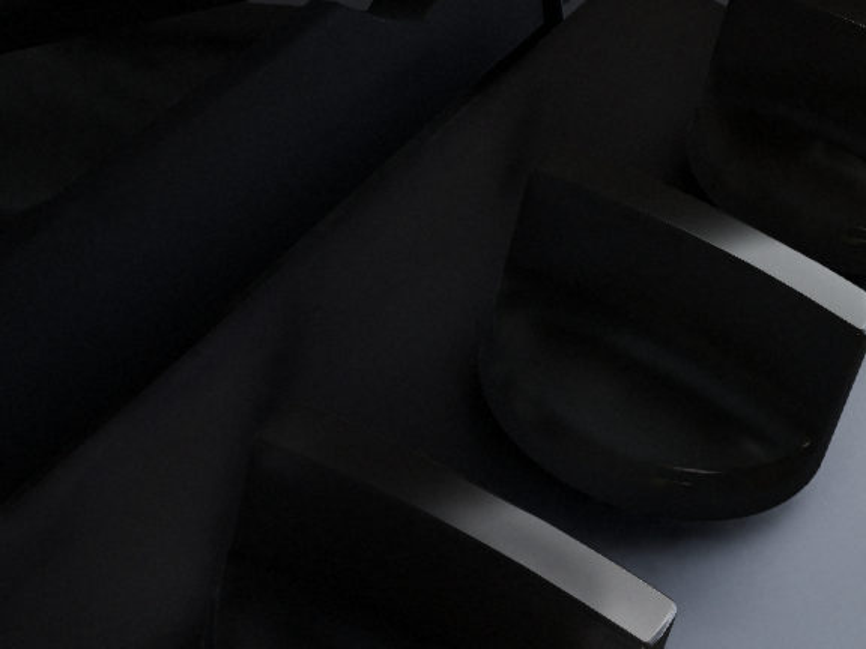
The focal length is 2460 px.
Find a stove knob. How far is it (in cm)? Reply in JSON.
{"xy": [630, 353], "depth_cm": 33.1}
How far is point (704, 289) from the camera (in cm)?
32.6
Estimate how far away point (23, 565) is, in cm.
29.9
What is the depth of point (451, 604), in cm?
27.4
